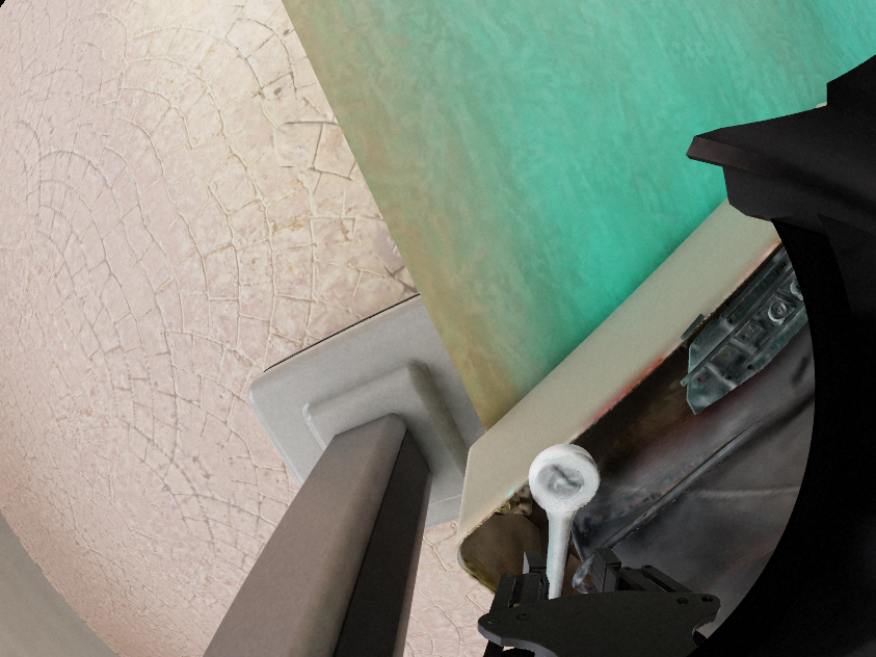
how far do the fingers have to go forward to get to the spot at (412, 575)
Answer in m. roughly 0.35 metres
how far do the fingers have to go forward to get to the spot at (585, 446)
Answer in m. roughly 0.06 metres
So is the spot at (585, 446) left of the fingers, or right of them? right
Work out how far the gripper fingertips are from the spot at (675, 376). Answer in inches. roughly 5 inches
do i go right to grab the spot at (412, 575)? no
